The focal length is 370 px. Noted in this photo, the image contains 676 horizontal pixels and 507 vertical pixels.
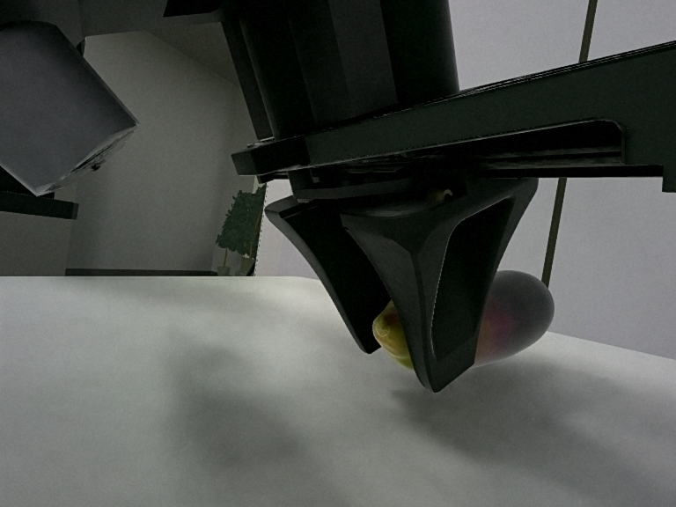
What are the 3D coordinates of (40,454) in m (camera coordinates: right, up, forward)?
(-0.068, -0.046, 0.084)

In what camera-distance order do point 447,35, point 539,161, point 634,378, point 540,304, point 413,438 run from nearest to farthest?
point 539,161 → point 447,35 → point 413,438 → point 540,304 → point 634,378

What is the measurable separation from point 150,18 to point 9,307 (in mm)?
177

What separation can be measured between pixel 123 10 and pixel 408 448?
13.6 cm

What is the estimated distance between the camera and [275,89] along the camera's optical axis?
3.72 inches

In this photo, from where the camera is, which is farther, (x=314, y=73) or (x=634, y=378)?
(x=634, y=378)

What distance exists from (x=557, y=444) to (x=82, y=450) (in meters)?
0.15

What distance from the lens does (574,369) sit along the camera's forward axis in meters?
0.24

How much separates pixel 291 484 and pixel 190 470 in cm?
2.4

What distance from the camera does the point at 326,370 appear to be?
16.9 cm

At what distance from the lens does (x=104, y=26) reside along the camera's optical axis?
0.287 feet

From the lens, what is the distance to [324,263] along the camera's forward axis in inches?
5.35

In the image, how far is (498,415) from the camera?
0.487ft

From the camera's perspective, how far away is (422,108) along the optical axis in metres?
0.07

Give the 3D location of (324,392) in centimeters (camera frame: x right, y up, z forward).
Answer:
(-0.5, -5.4, 14.4)

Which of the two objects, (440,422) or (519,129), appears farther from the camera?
(440,422)

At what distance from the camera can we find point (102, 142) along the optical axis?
6.6cm

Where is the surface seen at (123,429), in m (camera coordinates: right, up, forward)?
(-0.057, -0.047, 0.098)

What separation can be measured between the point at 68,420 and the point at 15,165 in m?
0.07

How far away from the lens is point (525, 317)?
18.2 cm

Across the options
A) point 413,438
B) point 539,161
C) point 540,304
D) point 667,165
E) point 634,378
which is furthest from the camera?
point 634,378

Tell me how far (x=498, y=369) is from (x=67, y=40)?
233mm
